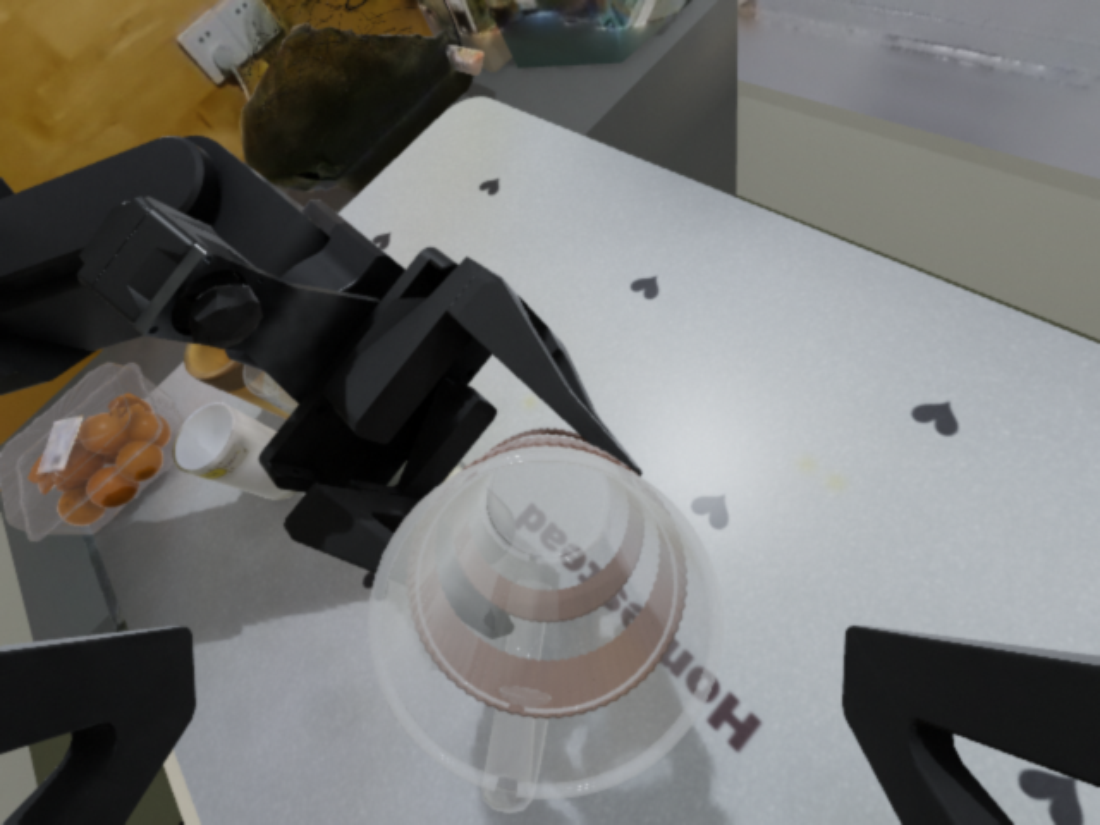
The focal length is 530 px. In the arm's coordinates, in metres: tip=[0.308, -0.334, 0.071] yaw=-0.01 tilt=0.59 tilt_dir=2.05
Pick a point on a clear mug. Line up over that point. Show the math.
Clear mug: pixel (562, 568)
Going straight down, the gripper lands at: (610, 666)
Error right in the picture ≈ -0.030 m
Error up in the picture ≈ 0.036 m
Picture right, in the arm's axes = (cos(yaw), sin(yaw)) = (cos(-0.01), sin(-0.01)) = (1.000, -0.010)
Picture up, in the arm's axes = (-sin(yaw), cos(yaw)) = (0.010, 1.000)
Move = error right · picture right + error up · picture up = -0.030 · (1.000, -0.010) + 0.036 · (0.010, 1.000) = (-0.030, 0.036) m
New position = tip + move = (0.308, -0.334) + (-0.030, 0.036) = (0.278, -0.298) m
Length of the move = √((-0.030)² + 0.036²) = 0.047 m
Already lined up (within 0.02 m)? 0.047 ≥ 0.02, so no
